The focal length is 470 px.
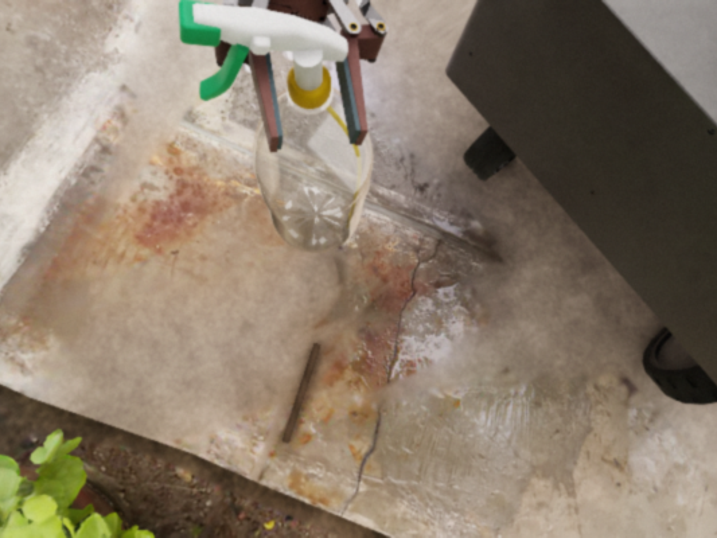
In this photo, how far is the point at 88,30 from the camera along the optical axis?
0.675 meters

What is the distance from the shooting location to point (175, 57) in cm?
67.7

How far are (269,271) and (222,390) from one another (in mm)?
172

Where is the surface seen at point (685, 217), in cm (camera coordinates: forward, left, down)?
(36.1, -25.1, -4.0)

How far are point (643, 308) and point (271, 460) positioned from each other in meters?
0.569

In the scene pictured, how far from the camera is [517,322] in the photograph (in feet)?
2.181

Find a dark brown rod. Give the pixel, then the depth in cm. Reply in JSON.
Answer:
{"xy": [285, 439], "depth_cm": 60.7}

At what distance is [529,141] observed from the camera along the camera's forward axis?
0.455m

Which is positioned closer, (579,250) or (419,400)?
(419,400)

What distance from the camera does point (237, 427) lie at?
0.616 m

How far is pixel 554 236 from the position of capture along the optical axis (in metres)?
0.686

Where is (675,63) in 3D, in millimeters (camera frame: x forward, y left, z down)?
(297, -201, -130)

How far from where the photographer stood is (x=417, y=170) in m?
0.683

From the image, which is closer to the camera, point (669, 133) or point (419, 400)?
point (669, 133)

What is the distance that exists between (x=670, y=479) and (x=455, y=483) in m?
0.304

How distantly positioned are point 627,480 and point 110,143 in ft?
2.824

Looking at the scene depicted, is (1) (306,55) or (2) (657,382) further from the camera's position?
(2) (657,382)

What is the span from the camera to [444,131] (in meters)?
0.694
